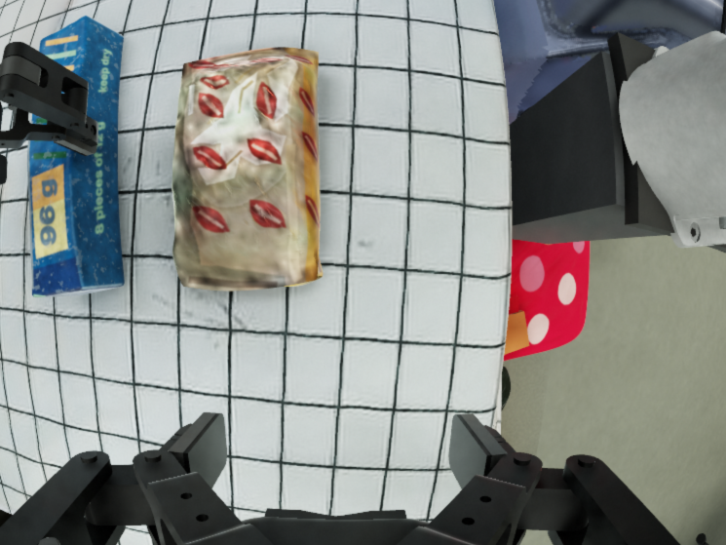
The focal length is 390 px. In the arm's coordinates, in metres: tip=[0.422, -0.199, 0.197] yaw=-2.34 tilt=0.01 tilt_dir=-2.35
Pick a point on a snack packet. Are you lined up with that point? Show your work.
Snack packet: pixel (250, 118)
Where the gripper would land: (338, 362)
Gap right in the picture ≈ -0.049 m
Gap up in the picture ≈ 0.149 m
Picture right, in the arm's axes = (cos(yaw), sin(yaw)) = (cos(-2.34), sin(-2.34)) = (-0.696, -0.718)
Picture up, in the arm's axes = (-sin(yaw), cos(yaw)) = (0.718, -0.696)
Move = gap right · picture right + gap up · picture up = -0.049 · (-0.696, -0.718) + 0.149 · (0.718, -0.696) = (0.141, -0.069) m
New position = tip + move = (0.422, -0.199) + (0.141, -0.069) = (0.563, -0.268) m
Length of the move = √(0.141² + (-0.069)²) = 0.157 m
Lined up (within 0.02 m)? 0.157 ≥ 0.02, so no
